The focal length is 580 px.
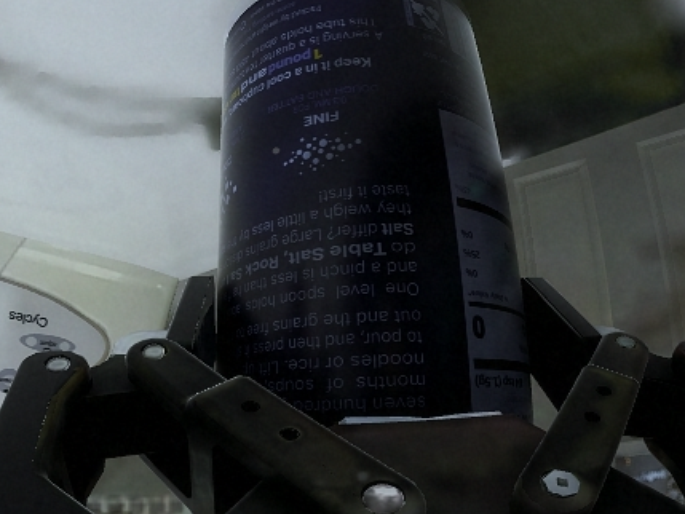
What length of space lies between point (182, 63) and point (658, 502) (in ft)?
0.658

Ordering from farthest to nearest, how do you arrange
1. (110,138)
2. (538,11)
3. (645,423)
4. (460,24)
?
(110,138)
(538,11)
(460,24)
(645,423)

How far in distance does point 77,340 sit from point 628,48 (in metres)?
0.418

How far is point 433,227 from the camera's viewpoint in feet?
0.416

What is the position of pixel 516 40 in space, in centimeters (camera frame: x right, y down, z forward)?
(6.6, -7.8, 19.9)

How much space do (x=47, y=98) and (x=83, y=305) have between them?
246 millimetres

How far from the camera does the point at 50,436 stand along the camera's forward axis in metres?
0.080

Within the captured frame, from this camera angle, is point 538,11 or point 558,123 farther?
point 558,123

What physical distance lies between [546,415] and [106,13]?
1383mm

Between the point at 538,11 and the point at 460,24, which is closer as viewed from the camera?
the point at 460,24

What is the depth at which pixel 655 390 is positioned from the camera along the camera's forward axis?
11.5cm

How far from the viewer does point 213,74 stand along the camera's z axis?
0.212 m

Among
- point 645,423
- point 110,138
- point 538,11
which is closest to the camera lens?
point 645,423

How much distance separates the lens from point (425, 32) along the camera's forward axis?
14.6cm

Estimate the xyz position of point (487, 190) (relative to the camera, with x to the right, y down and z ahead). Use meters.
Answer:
(0.036, -0.016, 0.140)

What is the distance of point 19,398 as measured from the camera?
3.43 inches

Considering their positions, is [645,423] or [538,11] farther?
[538,11]

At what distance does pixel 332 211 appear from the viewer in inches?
5.00

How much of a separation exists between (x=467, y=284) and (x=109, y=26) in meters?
0.146

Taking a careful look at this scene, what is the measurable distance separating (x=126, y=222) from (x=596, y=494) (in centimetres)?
34.1

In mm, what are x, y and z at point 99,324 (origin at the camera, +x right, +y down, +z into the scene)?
(-193, 56, 436)

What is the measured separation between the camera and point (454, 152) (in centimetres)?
13.6

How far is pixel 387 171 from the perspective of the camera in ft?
0.423
